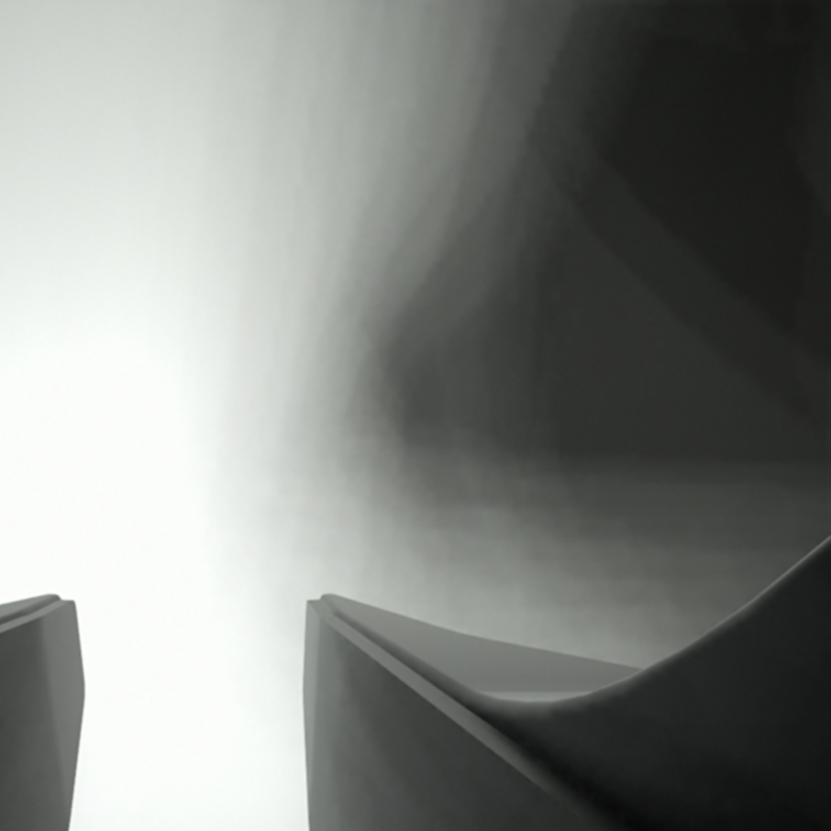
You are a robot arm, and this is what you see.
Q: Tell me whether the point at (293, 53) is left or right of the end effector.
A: Right, no doubt.
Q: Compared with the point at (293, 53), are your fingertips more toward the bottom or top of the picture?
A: The fingertips are closer to the bottom edge than the point at (293, 53).
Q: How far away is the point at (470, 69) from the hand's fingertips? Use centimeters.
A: The point at (470, 69) is 10.3 cm away.
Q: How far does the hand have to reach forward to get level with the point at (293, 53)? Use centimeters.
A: Something like 9.9 cm.
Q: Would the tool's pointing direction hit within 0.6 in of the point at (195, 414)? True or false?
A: false
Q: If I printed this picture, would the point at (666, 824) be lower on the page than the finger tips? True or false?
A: True.
